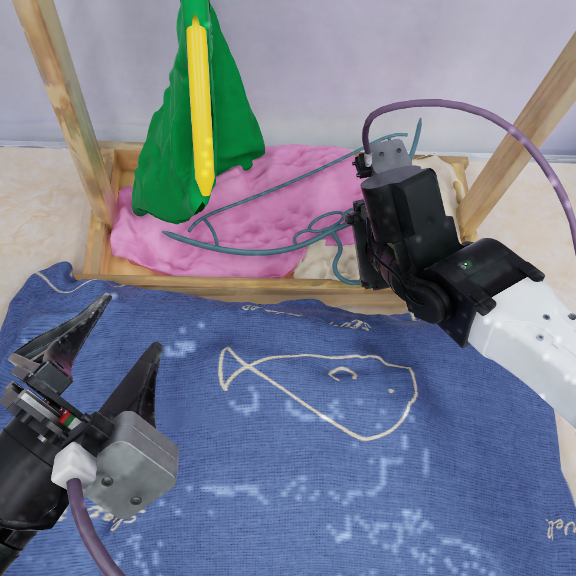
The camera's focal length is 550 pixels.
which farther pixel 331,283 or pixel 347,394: Pixel 331,283
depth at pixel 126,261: 79.9 centimetres
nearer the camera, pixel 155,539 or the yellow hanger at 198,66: The yellow hanger at 198,66
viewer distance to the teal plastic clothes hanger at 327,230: 73.2 centimetres
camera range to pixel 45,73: 52.5 centimetres
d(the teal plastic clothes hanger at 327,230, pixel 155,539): 41.6 centimetres
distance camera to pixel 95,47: 75.6 centimetres
